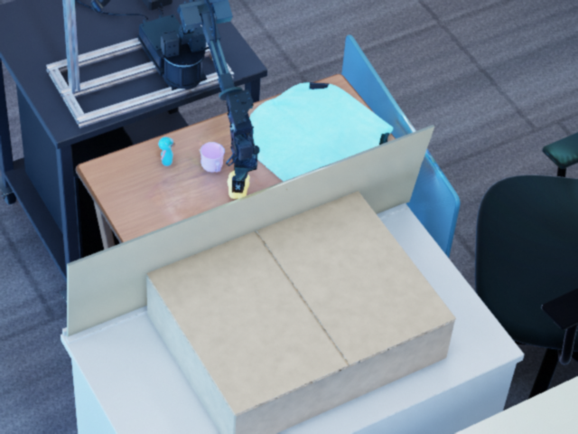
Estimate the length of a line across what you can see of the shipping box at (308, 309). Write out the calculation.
Actual size ~ 52.1 cm
Opposite edges: (180, 367), (414, 263)
Size in the image = sqrt((414 - 180)**2 + (367 - 263)**2) = 256 px
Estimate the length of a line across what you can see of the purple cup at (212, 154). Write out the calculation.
Actual size ~ 6.4 cm
Opposite edges: (212, 142), (212, 171)
Size in the image = 171 - 142 = 29 px
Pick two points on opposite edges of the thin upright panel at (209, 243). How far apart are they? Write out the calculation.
Actual size ~ 82.8 cm
Opposite edges: (66, 300), (423, 159)
Size in the image = sqrt((423 - 66)**2 + (300 - 159)**2) = 384 px
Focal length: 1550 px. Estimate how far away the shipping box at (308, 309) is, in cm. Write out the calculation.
Depth = focal length * actual size / size in the image = 1550 * 52.1 / 256 = 315.4 cm
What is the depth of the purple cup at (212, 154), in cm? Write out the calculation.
Depth = focal length * actual size / size in the image = 1550 * 6.4 / 29 = 342.1 cm
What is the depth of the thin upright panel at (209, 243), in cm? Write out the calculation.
Depth = focal length * actual size / size in the image = 1550 * 82.8 / 384 = 334.2 cm
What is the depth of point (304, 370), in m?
2.985
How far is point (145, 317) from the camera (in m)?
3.216
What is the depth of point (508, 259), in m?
3.560
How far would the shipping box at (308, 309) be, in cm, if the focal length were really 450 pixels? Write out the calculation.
Depth = focal length * actual size / size in the image = 450 * 52.1 / 256 = 91.6 cm
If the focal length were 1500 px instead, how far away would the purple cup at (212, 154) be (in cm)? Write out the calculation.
Depth = focal length * actual size / size in the image = 1500 * 6.4 / 29 = 331.0 cm
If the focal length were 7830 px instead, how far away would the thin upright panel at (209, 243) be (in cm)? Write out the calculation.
Depth = focal length * actual size / size in the image = 7830 * 82.8 / 384 = 1688.3 cm
